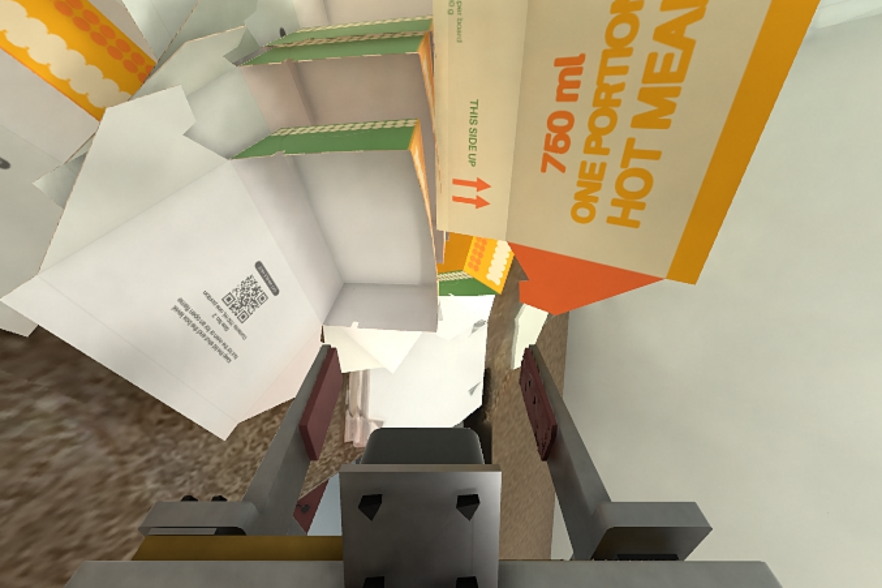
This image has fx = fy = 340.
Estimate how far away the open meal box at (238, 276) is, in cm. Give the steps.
Actual size ≈ 20.7 cm
Edges: (167, 405), (324, 125)
Apparent size = sqrt((324 - 167)^2 + (405 - 125)^2) = 321 px
Distance = focal length * actual size / apparent size = 340 * 20.7 / 321 = 21.9 cm
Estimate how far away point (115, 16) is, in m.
0.26
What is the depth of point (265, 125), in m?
0.23
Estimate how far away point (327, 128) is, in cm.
23.1
